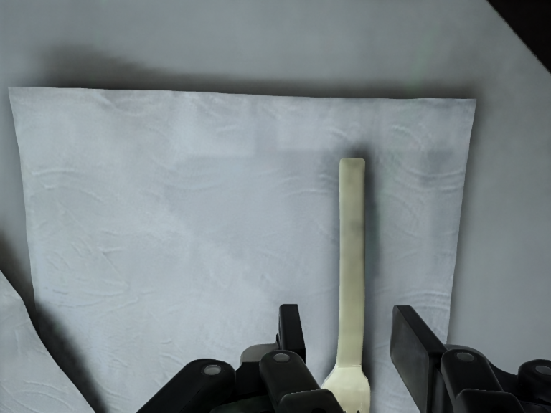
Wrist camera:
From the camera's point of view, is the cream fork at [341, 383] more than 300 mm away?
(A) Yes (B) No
B
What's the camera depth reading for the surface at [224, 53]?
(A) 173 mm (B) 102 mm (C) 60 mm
A
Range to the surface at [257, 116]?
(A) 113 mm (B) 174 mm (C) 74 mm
B
